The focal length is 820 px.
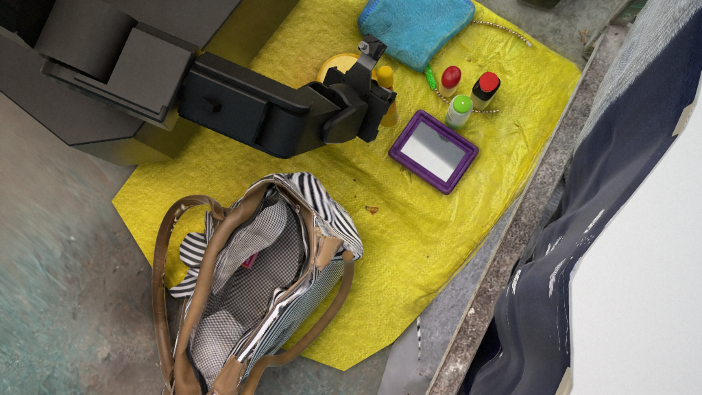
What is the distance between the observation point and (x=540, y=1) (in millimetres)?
1262

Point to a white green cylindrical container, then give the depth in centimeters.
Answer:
(455,123), 124.6 centimeters

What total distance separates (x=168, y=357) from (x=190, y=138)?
349 millimetres

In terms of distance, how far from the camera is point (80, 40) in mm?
959

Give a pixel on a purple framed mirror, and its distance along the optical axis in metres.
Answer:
(445, 147), 1.294 metres

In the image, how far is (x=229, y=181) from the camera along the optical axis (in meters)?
1.313

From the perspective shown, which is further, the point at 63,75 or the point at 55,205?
the point at 55,205

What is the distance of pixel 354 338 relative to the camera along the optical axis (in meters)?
1.281

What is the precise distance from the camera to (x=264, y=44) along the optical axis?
51.26 inches

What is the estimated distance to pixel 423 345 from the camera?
1.261m

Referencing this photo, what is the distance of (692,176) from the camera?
495 millimetres

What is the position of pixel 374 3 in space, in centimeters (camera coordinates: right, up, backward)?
(3.7, 30.7, -130.1)

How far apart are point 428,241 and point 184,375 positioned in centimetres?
42.7

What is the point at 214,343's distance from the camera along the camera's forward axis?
1.154 m

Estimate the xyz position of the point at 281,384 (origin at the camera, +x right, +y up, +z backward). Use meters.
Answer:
(-0.109, -0.292, -1.283)

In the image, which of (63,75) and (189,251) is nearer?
(63,75)

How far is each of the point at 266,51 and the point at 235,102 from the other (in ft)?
1.210

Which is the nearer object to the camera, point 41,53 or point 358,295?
point 41,53

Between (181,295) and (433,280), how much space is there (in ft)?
1.288
